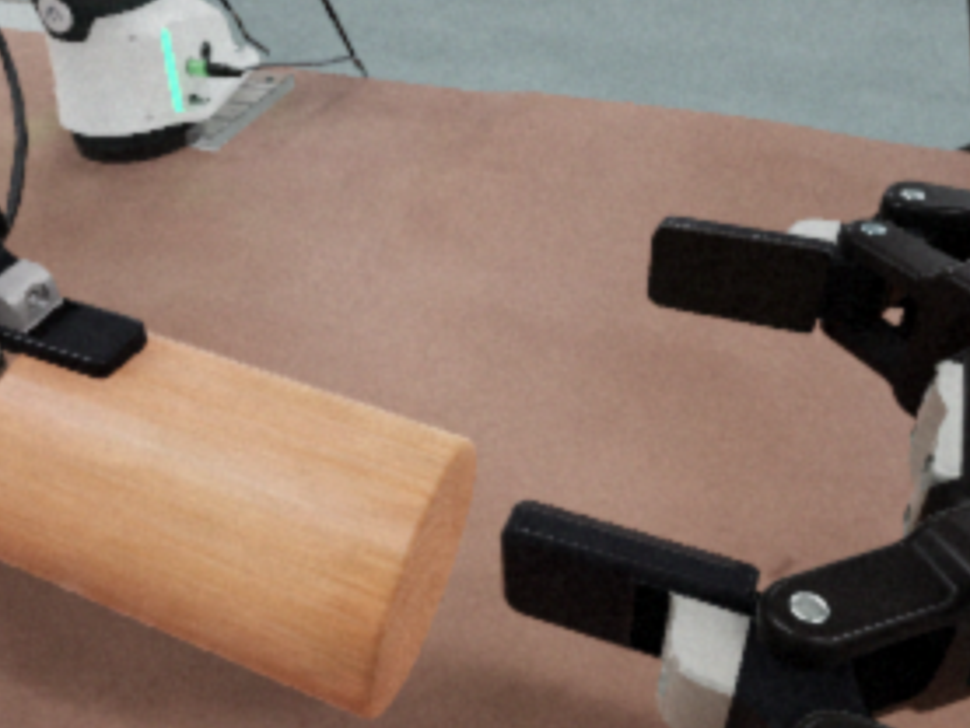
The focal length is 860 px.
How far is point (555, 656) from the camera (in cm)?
41.4
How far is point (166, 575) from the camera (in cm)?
22.1
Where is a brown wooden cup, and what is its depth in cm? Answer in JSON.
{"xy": [155, 526], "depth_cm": 22.0}
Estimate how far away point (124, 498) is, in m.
0.222
